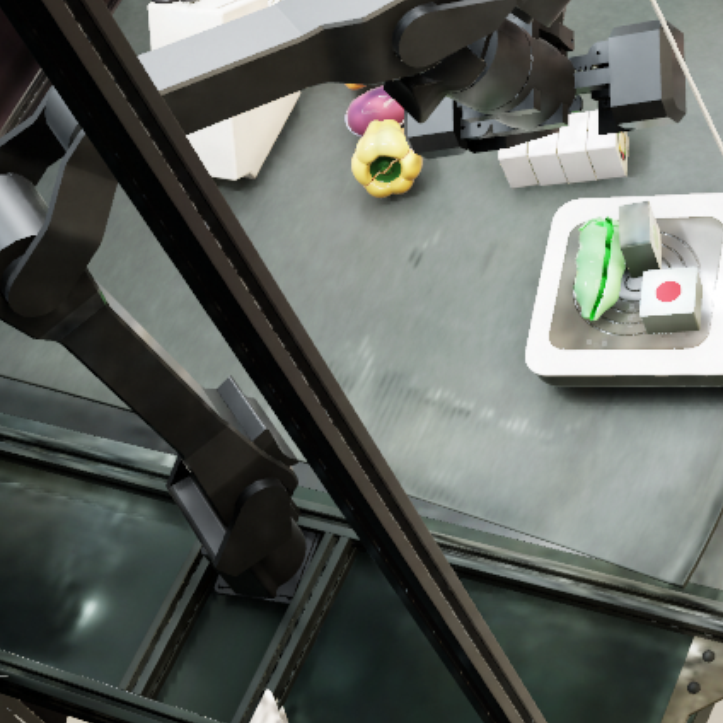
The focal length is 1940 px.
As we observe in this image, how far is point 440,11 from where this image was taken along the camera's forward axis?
41.88 inches

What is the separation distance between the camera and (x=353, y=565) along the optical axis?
4.379 ft

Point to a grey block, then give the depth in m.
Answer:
[642,260], 1.328 m

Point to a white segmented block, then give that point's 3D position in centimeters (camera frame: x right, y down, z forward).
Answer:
[577,166], at (16.1, -14.6, 144.5)

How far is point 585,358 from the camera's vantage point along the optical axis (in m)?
1.322

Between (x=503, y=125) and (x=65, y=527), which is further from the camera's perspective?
(x=65, y=527)

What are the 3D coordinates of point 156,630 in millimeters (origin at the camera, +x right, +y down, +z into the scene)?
(-141, 184, 1335)

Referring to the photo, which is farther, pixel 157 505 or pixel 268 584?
pixel 157 505

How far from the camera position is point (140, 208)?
65.2 cm

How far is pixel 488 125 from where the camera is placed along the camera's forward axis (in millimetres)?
1243

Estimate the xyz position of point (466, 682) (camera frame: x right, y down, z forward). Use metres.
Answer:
(0.050, 0.154, 0.926)

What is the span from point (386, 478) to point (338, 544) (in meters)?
0.535

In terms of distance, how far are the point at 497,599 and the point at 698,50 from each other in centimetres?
48.5

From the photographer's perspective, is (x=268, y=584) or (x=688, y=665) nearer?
(x=688, y=665)

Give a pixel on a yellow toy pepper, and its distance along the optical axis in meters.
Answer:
(403,169), 1.493 meters

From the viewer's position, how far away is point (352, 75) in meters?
1.079

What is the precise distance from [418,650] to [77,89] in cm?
73.4

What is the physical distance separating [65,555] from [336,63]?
20.03 inches

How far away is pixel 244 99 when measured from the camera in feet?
3.484

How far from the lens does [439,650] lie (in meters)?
0.902
